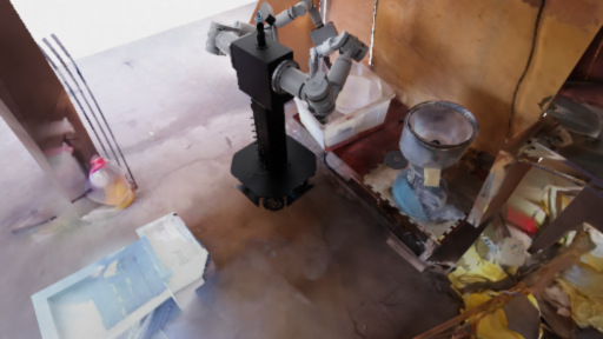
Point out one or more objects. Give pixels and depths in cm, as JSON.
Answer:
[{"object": "large round bowl", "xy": [435, 127], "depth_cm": 176.1}, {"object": "white plastic tub", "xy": [352, 128], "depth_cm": 228.6}, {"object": "light blue white box", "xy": [166, 251], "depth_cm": 204.9}]

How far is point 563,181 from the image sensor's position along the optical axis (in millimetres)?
1736

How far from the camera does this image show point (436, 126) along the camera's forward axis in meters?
1.76

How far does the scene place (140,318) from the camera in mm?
1755

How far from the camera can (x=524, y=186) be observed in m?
1.82

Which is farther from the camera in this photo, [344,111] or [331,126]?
[344,111]

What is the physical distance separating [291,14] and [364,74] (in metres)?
0.67

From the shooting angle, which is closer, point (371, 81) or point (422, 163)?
point (422, 163)

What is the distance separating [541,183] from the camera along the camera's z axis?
174.4 centimetres

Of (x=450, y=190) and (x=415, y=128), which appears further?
(x=450, y=190)

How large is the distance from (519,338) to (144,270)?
6.574ft

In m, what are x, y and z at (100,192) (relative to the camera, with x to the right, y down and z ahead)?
(-1.281, 0.146, 2.243)

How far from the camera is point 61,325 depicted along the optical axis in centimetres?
177.6

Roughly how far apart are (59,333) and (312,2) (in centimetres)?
219.6

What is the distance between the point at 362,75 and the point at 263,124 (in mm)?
879

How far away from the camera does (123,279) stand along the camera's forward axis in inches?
76.21

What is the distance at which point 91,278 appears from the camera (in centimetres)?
193.0

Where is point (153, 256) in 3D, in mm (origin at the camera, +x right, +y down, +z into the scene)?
(-834, 489, 1985)
